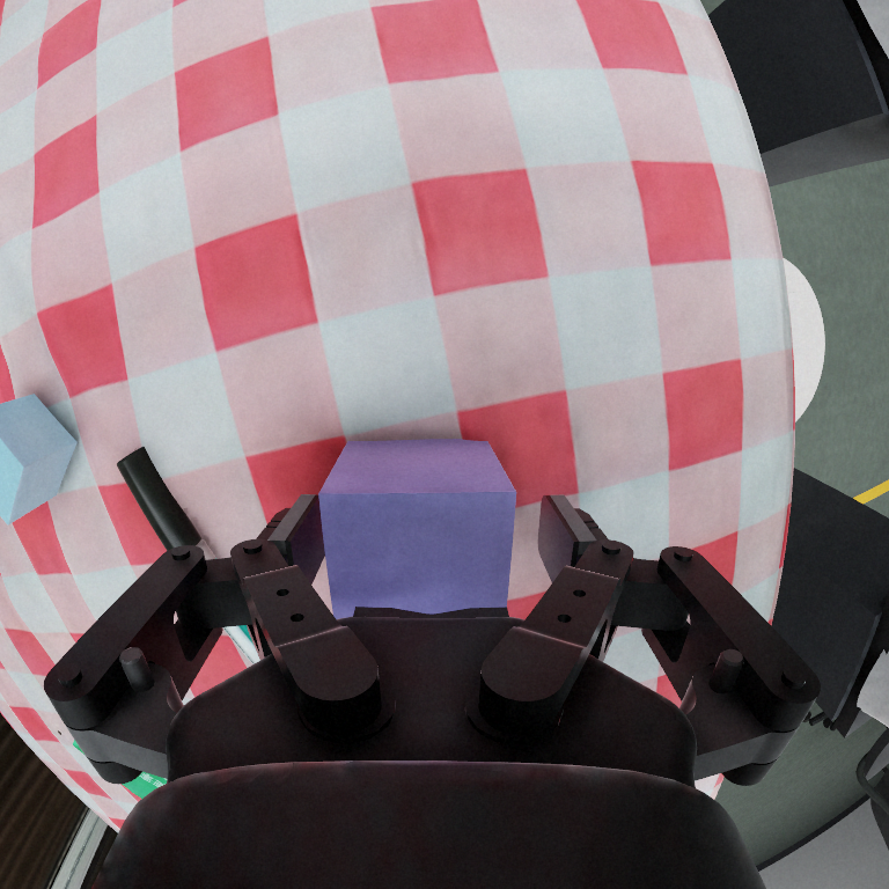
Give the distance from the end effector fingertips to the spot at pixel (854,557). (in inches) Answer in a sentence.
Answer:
The straight-line distance between the gripper tips and the spot at pixel (854,557) is 17 inches.
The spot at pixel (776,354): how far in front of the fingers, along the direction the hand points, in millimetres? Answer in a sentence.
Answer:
Depth-wise, along the approach, the spot at pixel (776,354) lies in front of the fingers by 22 millimetres.
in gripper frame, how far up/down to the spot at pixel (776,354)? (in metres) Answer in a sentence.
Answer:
The TCP, moving up or down in the gripper's own frame to center on the spot at pixel (776,354), needs to go 0.06 metres up.
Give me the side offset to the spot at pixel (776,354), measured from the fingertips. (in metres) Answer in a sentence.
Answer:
The lateral shift required before the jaws line up with the spot at pixel (776,354) is 0.15 metres right.
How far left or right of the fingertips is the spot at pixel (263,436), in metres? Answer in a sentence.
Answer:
The lateral offset of the spot at pixel (263,436) from the gripper fingertips is 0.06 metres left.
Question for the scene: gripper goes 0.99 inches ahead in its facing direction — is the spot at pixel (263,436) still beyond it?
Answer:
No.
